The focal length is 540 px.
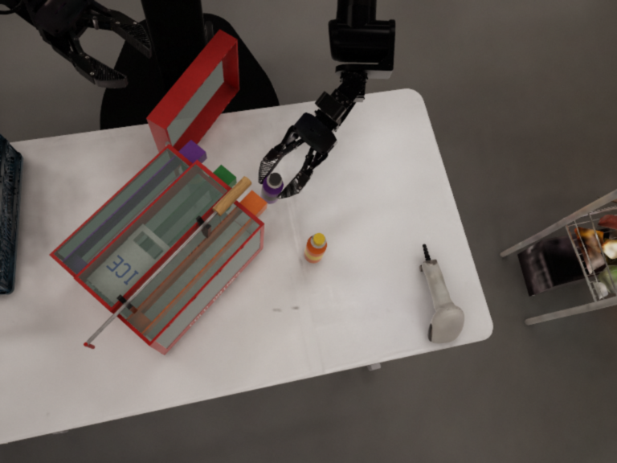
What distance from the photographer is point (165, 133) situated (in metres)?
0.988

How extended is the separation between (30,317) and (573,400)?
66.70 inches

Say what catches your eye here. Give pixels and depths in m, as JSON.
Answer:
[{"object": "long rod", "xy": [225, 205], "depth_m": 0.912}, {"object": "purple bottle", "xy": [270, 190], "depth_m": 1.037}, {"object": "orange bottle", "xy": [315, 245], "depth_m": 1.035}, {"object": "scanner", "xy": [448, 314], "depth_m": 1.030}, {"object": "white wire rack", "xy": [613, 300], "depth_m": 1.445}]

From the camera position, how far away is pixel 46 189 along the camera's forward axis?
1120mm

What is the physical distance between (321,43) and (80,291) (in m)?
1.527

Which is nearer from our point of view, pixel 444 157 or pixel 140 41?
pixel 140 41

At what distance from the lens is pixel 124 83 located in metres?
0.857

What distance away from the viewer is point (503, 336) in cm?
188.4

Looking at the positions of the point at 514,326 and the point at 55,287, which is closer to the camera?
the point at 55,287

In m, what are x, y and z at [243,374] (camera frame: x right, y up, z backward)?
(-0.125, -0.275, -1.042)

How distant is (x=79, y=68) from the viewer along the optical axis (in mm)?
837

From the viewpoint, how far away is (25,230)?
3.572ft

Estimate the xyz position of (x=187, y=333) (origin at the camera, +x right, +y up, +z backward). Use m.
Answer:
(-0.237, -0.199, -1.056)

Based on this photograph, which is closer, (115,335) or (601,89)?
(115,335)

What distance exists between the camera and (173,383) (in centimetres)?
102.4

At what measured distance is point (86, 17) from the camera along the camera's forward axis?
85.4cm

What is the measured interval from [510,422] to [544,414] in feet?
0.405

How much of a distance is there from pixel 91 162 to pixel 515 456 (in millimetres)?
1564
